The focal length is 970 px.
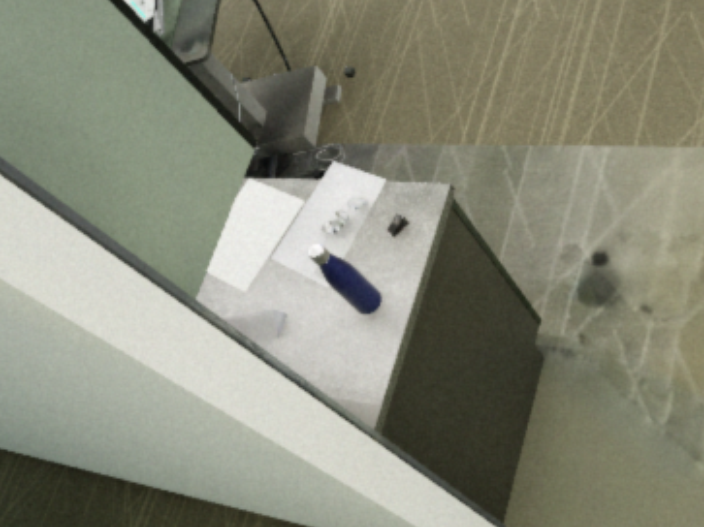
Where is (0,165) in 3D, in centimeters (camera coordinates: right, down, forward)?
(-45.3, -12.6, 127.2)

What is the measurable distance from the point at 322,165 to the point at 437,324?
156.1cm

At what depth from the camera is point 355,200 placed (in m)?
2.402

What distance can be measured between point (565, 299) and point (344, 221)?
969 mm

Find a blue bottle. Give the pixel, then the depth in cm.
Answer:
(361, 301), 220.9 cm

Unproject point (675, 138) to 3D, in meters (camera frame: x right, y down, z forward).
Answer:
(1.047, -0.405, 3.097)

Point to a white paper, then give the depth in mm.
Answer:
(303,233), 2473 mm

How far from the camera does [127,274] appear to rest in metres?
1.464

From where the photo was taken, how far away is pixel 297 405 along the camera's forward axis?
1854mm

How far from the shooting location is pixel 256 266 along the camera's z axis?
8.185 ft

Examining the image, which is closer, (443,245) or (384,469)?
(384,469)

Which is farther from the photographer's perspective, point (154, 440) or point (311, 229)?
point (311, 229)

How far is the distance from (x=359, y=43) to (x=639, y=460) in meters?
2.116

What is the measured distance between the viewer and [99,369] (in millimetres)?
1656

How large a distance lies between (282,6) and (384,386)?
2.643 meters

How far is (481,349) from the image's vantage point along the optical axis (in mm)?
2568

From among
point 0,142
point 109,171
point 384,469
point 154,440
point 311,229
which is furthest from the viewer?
point 311,229

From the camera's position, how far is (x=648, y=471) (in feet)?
8.698

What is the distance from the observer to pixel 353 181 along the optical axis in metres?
2.477
